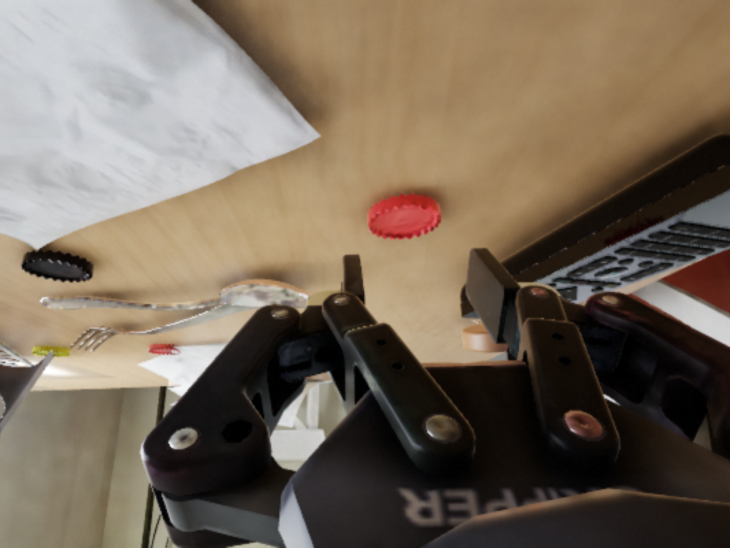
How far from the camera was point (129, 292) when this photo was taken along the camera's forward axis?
0.868ft

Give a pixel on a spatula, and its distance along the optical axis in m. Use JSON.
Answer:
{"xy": [4, 382], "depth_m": 0.313}

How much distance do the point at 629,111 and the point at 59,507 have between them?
55.06 inches

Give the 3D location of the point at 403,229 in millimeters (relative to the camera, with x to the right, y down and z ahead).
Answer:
(17, -21, 194)

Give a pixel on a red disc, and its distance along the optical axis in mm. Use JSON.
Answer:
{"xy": [382, 221], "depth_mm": 185}

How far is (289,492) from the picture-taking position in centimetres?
7.2

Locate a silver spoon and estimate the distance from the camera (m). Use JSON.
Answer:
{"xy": [252, 291], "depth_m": 0.266}

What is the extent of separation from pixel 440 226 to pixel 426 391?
132 mm

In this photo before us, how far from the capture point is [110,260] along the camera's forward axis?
0.711ft

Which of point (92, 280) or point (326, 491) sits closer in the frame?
point (326, 491)

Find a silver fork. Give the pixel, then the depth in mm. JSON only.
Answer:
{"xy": [204, 317], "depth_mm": 306}

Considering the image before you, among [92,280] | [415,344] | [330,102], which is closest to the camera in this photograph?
[330,102]

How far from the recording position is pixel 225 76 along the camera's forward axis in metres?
0.103

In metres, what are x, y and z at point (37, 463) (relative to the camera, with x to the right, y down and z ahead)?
(-0.787, 0.455, 0.938)

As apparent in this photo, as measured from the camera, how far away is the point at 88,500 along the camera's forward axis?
3.730 ft

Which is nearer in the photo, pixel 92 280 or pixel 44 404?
pixel 92 280

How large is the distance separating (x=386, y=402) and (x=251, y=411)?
0.028 metres

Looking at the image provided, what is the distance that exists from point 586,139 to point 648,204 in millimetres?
37

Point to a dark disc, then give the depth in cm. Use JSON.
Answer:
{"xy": [74, 267], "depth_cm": 21.0}

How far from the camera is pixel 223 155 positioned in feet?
0.437

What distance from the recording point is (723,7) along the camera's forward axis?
0.105 meters

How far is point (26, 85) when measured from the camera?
0.102 metres
